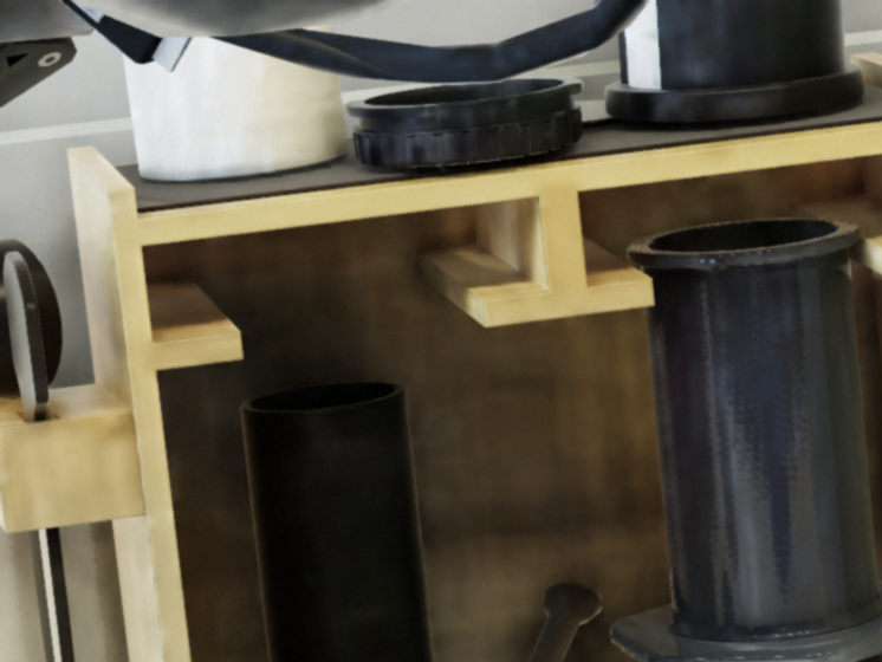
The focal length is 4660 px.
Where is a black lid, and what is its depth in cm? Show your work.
Pixel: (390, 121)
Edge pixels: (353, 134), (581, 111)
Size in the image = √((581 − 353)² + (134 − 111)²) = 229 px
Real size ≈ 6.6 cm
Distance from the camera = focal length × real size ÷ size in the image = 4660 × 6.6 ÷ 229 = 134.3 cm
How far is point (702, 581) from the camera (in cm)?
137.9
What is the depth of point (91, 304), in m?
1.401
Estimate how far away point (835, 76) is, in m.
1.372
